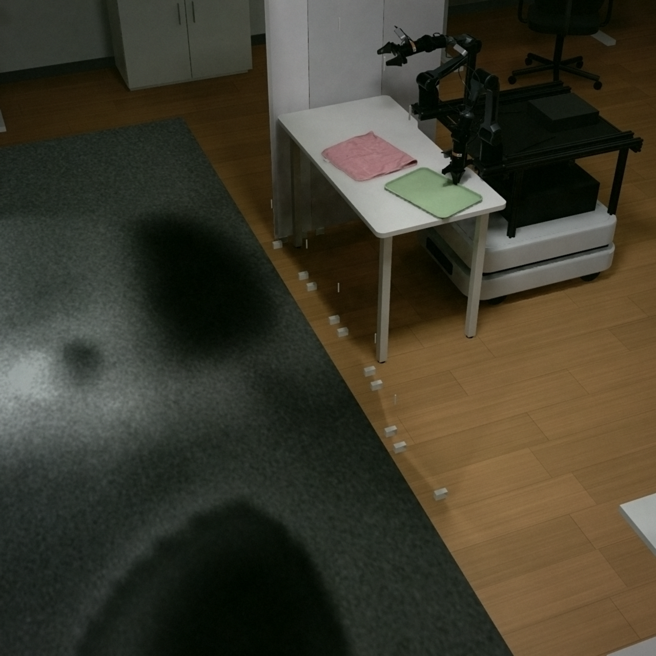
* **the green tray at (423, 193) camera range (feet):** 14.0
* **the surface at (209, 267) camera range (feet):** 16.9
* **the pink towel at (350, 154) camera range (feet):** 14.8
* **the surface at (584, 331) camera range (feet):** 15.5
